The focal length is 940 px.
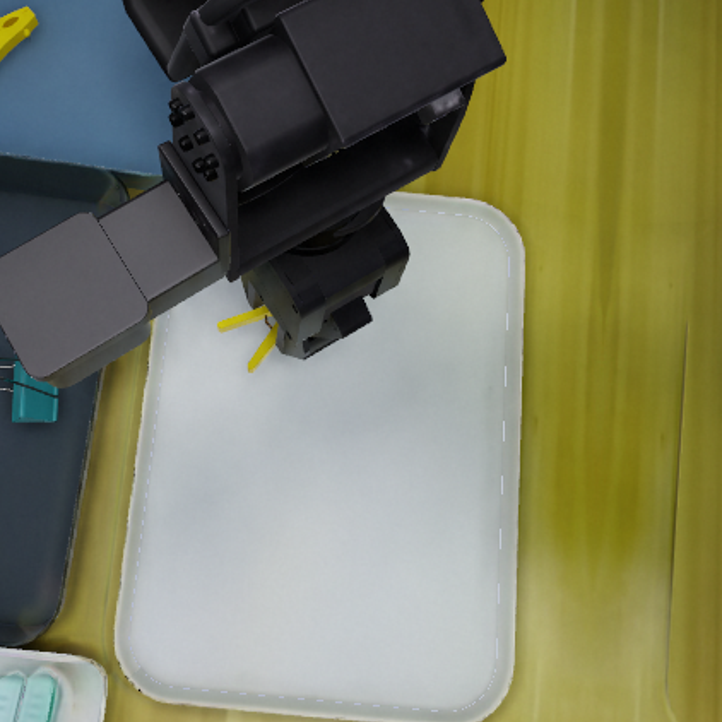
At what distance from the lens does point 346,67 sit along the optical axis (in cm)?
26.9

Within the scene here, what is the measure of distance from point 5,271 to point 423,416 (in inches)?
12.00

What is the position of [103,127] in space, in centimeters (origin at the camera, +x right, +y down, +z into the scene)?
(-16.4, -14.9, 58.3)

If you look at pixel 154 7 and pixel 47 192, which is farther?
pixel 47 192

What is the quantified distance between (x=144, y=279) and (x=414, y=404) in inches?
10.94

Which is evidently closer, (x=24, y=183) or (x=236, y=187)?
(x=236, y=187)

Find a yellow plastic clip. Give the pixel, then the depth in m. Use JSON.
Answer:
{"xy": [11, 35], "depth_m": 0.579}

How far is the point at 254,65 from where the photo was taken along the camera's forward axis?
26.4 centimetres

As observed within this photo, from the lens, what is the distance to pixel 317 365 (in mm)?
564

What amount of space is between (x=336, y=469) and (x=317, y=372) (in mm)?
59

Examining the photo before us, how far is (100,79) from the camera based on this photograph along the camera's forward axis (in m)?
0.590

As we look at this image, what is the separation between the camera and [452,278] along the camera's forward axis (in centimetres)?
58.5

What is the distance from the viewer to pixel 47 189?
561mm

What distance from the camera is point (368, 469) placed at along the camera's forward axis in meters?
0.554

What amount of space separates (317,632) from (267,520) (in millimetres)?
67

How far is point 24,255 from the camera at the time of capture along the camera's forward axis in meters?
0.313

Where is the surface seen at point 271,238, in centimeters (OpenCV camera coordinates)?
(-3.3, -4.4, 33.7)

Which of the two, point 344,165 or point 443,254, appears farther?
point 443,254
